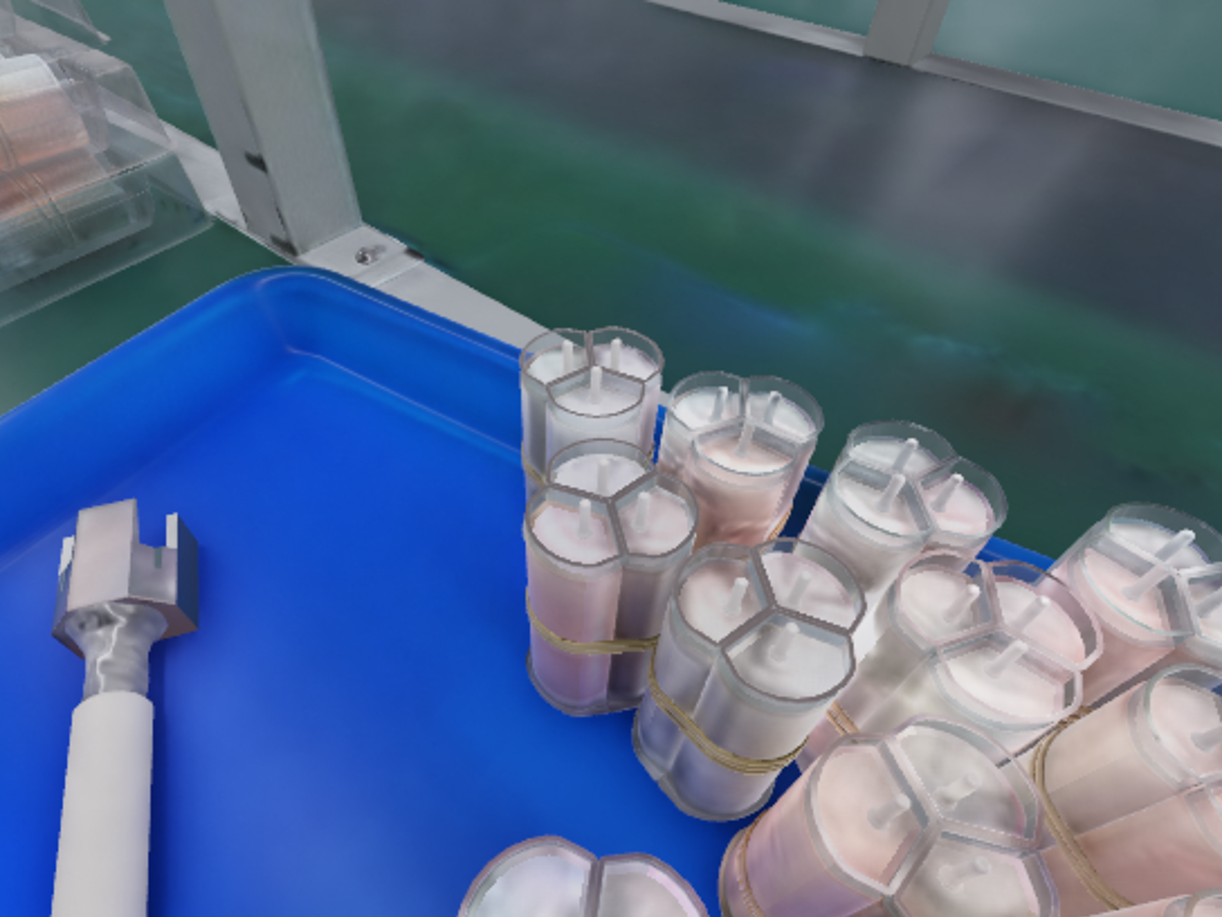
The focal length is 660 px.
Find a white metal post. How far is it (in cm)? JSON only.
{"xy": [234, 68], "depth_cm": 24.7}
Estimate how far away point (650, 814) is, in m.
0.156
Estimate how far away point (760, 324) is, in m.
0.286
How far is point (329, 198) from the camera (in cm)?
30.2
